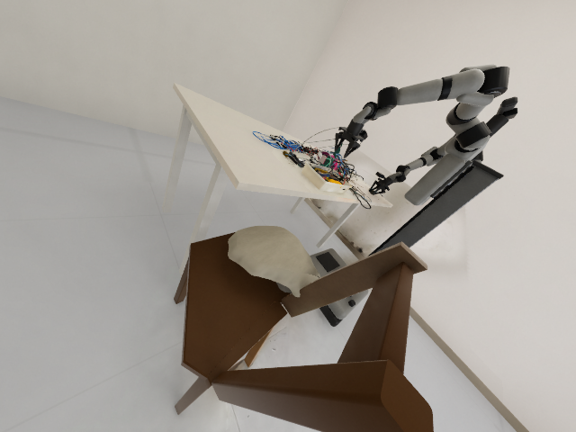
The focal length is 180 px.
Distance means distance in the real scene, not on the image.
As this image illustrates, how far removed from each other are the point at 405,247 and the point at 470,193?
837 mm

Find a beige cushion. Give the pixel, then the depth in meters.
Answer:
(276, 257), 0.637 meters

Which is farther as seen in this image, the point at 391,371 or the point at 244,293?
the point at 244,293

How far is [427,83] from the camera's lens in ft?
1.912

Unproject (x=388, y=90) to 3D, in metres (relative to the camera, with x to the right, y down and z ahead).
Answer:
(0.341, -0.427, 0.617)

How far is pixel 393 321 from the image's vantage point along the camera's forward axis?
20.5cm

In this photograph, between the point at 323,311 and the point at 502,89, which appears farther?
the point at 323,311

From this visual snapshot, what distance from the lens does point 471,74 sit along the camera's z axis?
0.534 metres

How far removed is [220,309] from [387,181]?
1.234 m

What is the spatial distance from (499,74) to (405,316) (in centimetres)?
78.0

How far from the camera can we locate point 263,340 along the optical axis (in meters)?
0.765

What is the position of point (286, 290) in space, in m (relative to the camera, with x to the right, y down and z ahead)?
(-0.005, 0.280, 0.684)

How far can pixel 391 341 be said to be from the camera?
180 mm

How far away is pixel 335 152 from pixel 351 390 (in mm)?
1072

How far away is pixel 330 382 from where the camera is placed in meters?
0.167

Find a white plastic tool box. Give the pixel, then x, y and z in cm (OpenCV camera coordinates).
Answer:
(308, 170), at (9.1, -20.5, 81.8)

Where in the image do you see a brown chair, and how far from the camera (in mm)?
(319, 393), 165 mm

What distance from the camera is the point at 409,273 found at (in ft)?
1.086

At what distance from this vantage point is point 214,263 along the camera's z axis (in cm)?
68.7

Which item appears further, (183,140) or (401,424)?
(183,140)
